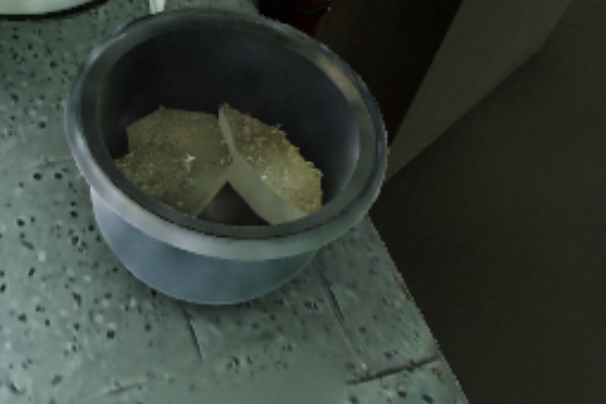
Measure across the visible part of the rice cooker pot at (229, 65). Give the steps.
Actual size ≈ 30.5 cm
Edges: (104, 238), (325, 47)
Size in pixels = √((325 − 104)² + (238 − 47)²) = 292 px
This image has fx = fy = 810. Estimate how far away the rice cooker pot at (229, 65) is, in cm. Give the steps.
Depth = focal length × actual size ÷ size in pixels = 810 × 30.5 ÷ 292 = 84.6 cm
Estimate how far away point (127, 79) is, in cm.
83.2
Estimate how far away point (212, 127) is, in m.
0.897
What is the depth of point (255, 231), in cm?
69.6
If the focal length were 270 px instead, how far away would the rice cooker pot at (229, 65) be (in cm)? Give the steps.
Depth = focal length × actual size ÷ size in pixels = 270 × 30.5 ÷ 292 = 28.2 cm
